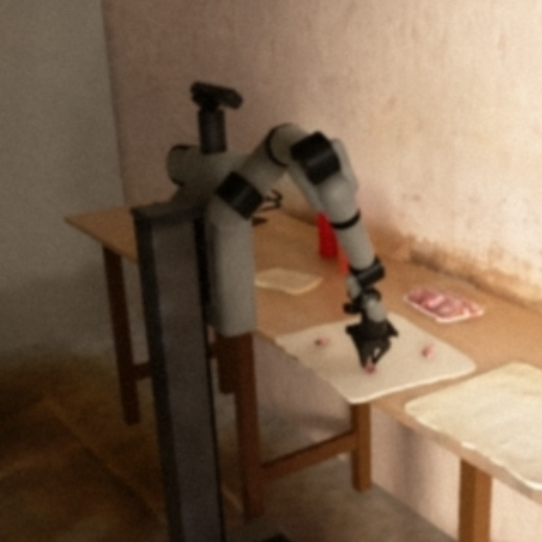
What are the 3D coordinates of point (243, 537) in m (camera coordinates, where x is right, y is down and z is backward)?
(-0.078, 0.755, -2.575)

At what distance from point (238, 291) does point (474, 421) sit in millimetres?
617

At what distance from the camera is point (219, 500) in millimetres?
2249

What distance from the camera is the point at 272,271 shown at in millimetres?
2681

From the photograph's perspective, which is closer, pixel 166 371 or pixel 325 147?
pixel 325 147

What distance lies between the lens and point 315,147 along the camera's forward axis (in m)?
1.659

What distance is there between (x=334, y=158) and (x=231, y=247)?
44.7cm

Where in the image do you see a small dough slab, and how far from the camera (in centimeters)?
(298, 282), 257.2 centimeters

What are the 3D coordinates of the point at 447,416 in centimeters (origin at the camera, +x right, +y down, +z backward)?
(35.2, 29.2, -179.5)

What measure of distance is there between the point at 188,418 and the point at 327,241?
33.89 inches

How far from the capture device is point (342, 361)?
6.801 feet

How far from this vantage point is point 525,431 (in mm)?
1715

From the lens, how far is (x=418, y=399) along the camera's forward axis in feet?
6.145

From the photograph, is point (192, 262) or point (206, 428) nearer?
point (192, 262)

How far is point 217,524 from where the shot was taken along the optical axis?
7.396 ft

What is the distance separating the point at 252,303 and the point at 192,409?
0.933 ft

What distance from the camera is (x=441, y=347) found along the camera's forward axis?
2.112 metres
